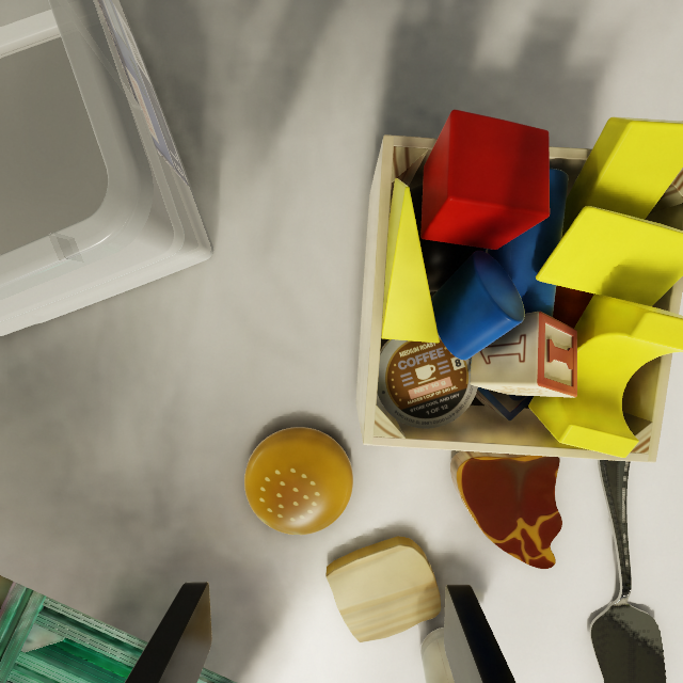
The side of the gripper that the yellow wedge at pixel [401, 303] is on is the right.
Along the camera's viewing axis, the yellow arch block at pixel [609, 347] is 5 inches out.
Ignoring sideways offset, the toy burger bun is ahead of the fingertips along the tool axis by 3 inches.
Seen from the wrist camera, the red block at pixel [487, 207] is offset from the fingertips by 2 inches to the right.
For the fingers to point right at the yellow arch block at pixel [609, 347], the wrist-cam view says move up.
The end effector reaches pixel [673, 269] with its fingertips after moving 5 inches to the right, 4 inches up and 1 inch forward.
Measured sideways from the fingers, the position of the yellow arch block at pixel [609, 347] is 5 inches to the right.
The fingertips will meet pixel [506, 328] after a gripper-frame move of 3 inches to the right, 3 inches up and 1 inch forward.
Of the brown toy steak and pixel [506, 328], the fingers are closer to pixel [506, 328].
